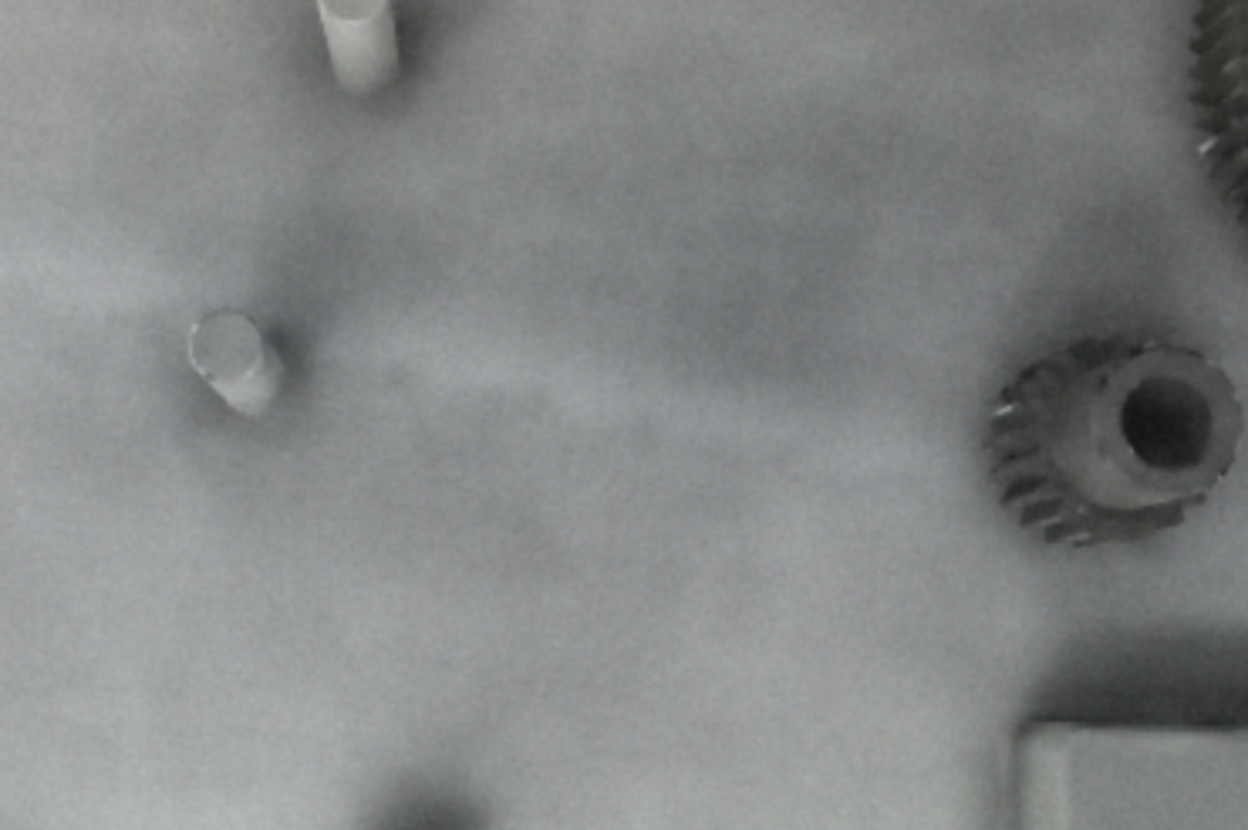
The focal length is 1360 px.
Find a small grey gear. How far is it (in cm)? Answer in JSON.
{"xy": [1138, 443], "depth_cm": 15.4}
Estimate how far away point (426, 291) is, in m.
0.16
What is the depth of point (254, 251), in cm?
15.7
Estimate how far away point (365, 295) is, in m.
0.16
